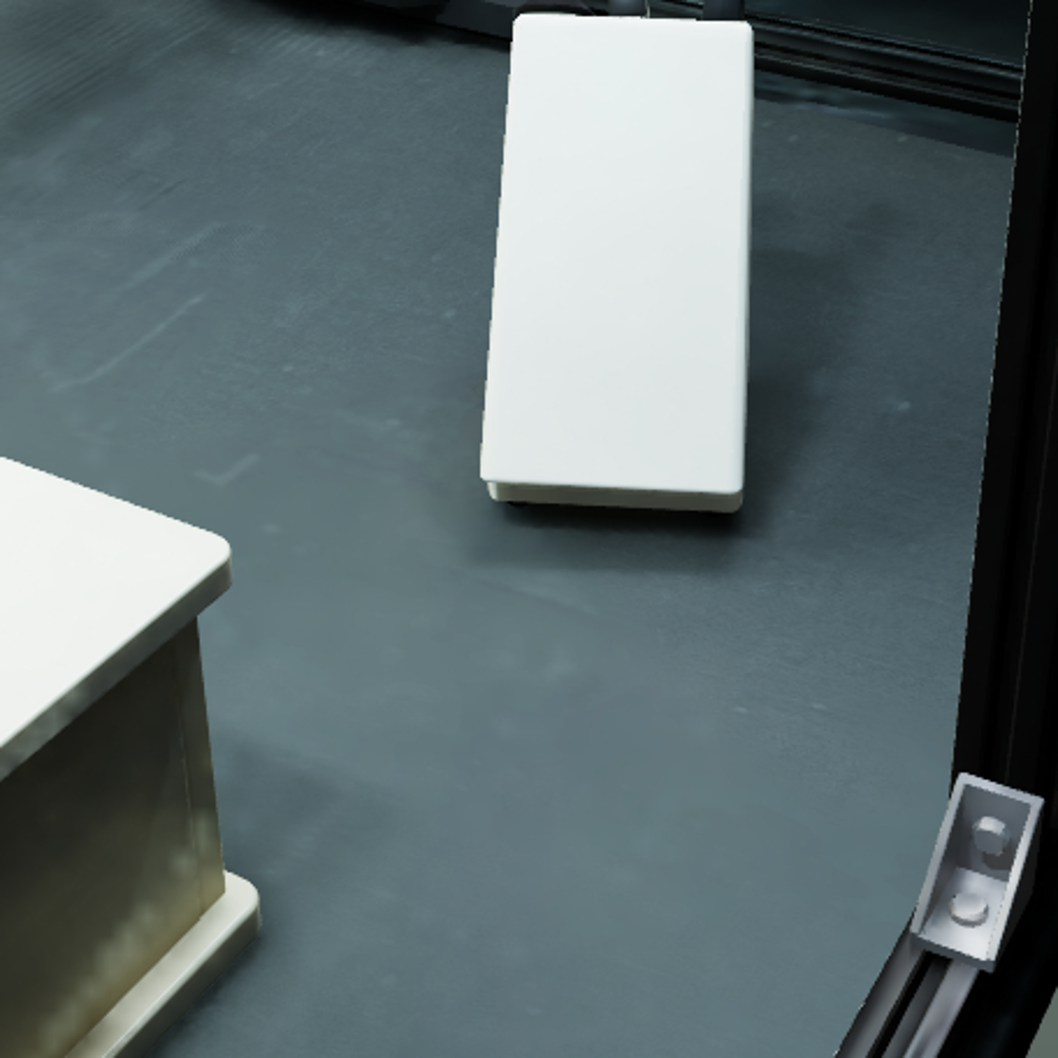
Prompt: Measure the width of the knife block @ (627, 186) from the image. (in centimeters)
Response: I'd estimate 7.3 cm.

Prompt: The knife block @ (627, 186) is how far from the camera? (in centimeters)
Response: About 66.0 cm.

